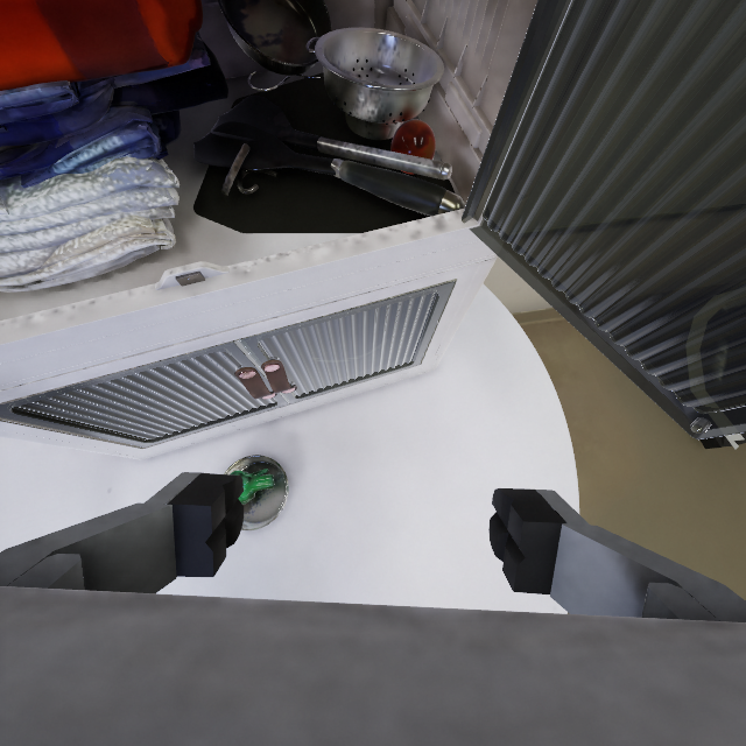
Question for the scene: gripper goes 20 cm ahead in its facing direction — is the turner at (250, 107) still beyond it? Write 1 for yes and 0 for no.
Answer:
1
Is the black spoon at (273, 154) inside 14 cm of the manipulator's finger tips? Write 1 for yes and 0 for no.
Answer:
0
How far away from the fingertips is the white cloth at (91, 219), in centimeters?
Answer:
25.3
Please give the three-axis offset from the jaws to the blue cloth at (150, 118). (in centimeters) Count left and down and forward as positive.
Answer:
(+12.9, -16.4, +13.1)
How far must the end effector travel sideways and vertically to aim directly at the small colander at (365, 64), in centimeters? Use signs: + is left and down.
Answer:
(+0.7, -27.2)
The small colander at (365, 64) — how far ahead of the fingertips along the approach axis, in centimeters?
Answer:
25.6
how far is the surface at (349, 33) in front of gripper along the direction its pointing
(in centimeters)
Answer:
23.5
How far above or below the gripper's pointing line does the turner at (250, 107) sit in the in-hand camera, in centimeters? Use signs: + is down.
Answer:
-23.8
